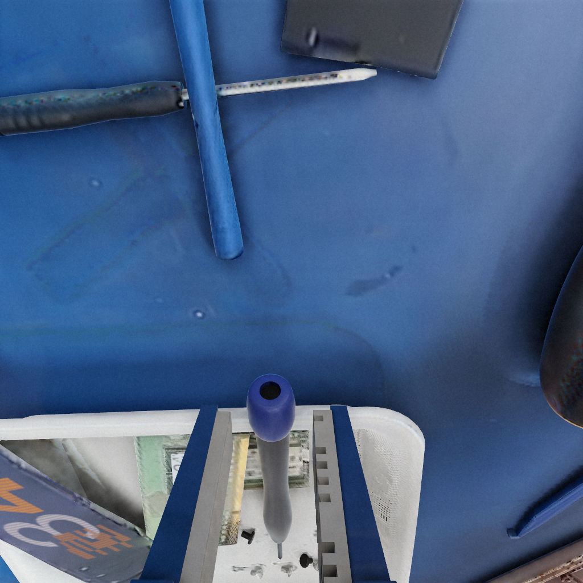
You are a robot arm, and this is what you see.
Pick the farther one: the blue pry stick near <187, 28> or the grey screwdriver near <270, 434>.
Checking the blue pry stick near <187, 28> against the grey screwdriver near <270, 434>, the farther from the camera turns out to be the grey screwdriver.
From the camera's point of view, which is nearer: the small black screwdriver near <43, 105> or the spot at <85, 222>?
Measured from the camera, the closer of the small black screwdriver near <43, 105> and the spot at <85, 222> is the small black screwdriver near <43, 105>.
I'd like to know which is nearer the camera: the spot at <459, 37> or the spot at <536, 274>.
Between the spot at <459, 37> and the spot at <536, 274>, the lens is nearest to the spot at <459, 37>.
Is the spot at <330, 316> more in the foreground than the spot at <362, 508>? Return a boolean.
False
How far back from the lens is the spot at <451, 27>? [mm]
From the lens, the spot at <451, 27> is about 94 mm away.
